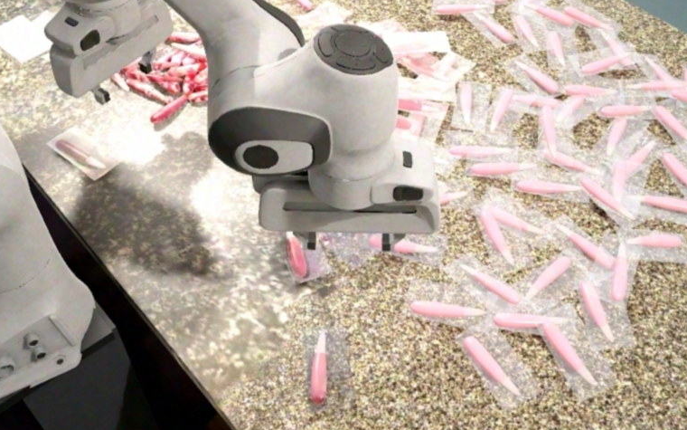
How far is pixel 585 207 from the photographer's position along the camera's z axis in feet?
3.705

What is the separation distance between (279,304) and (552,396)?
0.371m

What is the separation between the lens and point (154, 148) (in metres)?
1.193

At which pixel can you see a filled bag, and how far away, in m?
(332, 344), 0.960 m

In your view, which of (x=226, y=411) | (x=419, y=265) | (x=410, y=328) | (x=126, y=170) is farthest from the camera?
(x=126, y=170)

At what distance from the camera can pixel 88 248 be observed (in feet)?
3.522

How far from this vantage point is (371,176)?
0.727m

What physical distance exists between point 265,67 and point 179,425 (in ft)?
4.010

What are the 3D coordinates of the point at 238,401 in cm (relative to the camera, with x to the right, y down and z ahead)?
(-13.0, 22.9, 92.1)

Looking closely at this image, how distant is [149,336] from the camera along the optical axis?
1.828 m

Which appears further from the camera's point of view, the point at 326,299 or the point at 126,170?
the point at 126,170

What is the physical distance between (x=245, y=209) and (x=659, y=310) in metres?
0.601

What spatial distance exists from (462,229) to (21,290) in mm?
599

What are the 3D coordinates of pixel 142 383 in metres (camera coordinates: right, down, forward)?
(-0.471, 0.393, 1.749)

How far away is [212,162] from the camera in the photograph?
46.26 inches

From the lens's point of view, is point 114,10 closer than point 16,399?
No

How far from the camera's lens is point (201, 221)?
3.607 feet

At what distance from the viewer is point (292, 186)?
2.562ft
